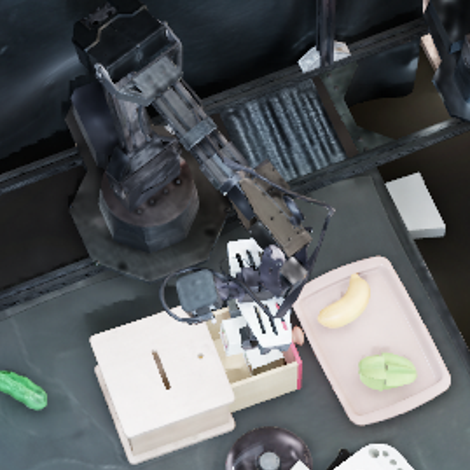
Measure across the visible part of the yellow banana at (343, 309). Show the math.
Actual size ≈ 8.1 cm
Edges: (328, 327), (366, 282)
Size in the image = √((366 − 328)² + (327 − 282)²) = 59 px
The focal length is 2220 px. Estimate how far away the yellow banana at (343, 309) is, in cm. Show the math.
Distance = focal length × actual size / size in the image = 2220 × 8.1 / 59 = 304.8 cm
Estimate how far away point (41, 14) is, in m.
2.770
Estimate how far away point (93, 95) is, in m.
3.052
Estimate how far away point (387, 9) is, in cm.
319.5
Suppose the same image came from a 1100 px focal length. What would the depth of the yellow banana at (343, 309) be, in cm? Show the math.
Distance = focal length × actual size / size in the image = 1100 × 8.1 / 59 = 151.0 cm
